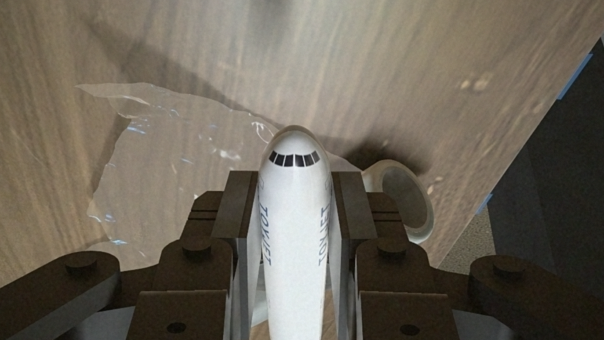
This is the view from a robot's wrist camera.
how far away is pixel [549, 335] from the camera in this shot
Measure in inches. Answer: 3.9 inches
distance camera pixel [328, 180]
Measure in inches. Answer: 5.8 inches
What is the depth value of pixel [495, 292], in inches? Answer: 4.2 inches
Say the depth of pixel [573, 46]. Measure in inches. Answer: 11.1 inches
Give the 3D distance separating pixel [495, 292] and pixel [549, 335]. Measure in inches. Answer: 0.4 inches
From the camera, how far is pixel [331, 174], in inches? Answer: 6.1 inches
